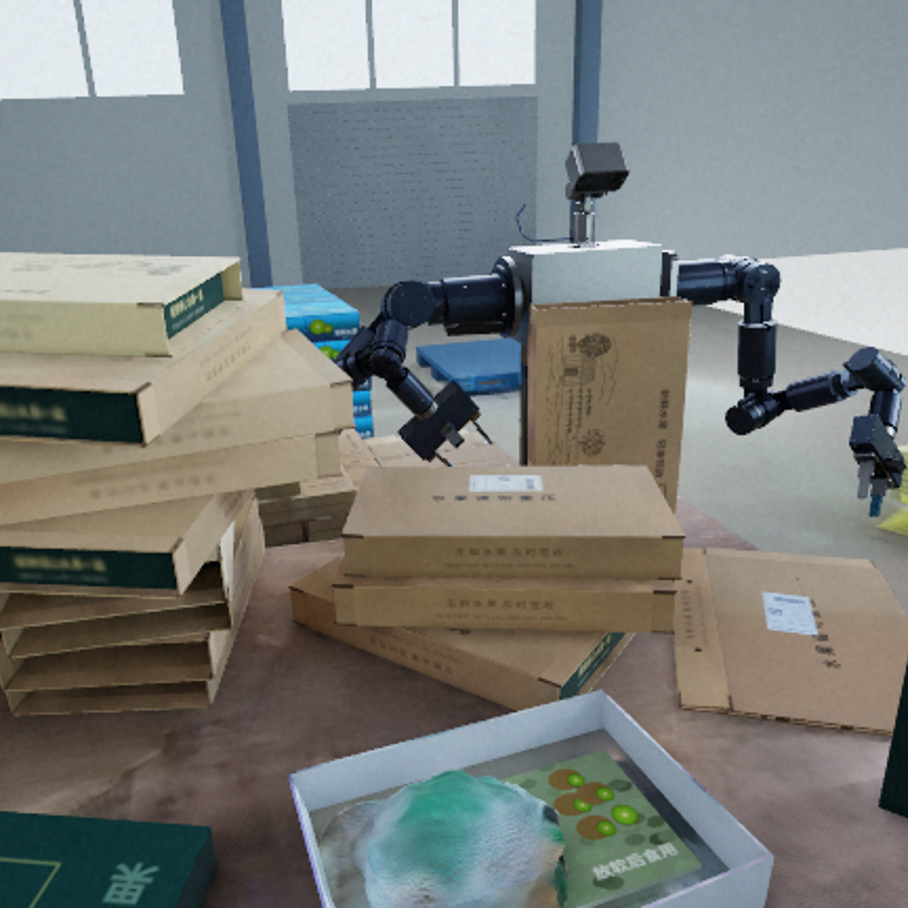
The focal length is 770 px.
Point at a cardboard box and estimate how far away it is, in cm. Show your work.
Pixel: (423, 597)
Edge pixels: (334, 590), (672, 614)
Size in pixels = √((672 − 334)² + (614 − 590)²) = 339 px
Real size ≈ 52.7 cm
Depth = focal length × real size ÷ size in pixels = 770 × 52.7 ÷ 339 = 119.7 cm
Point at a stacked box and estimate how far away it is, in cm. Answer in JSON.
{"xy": [297, 455], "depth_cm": 112.1}
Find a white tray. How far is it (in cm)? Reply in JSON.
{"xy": [509, 755], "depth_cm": 106.7}
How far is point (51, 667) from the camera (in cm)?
119.8
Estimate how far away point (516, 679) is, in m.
1.14
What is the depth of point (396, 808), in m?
0.92
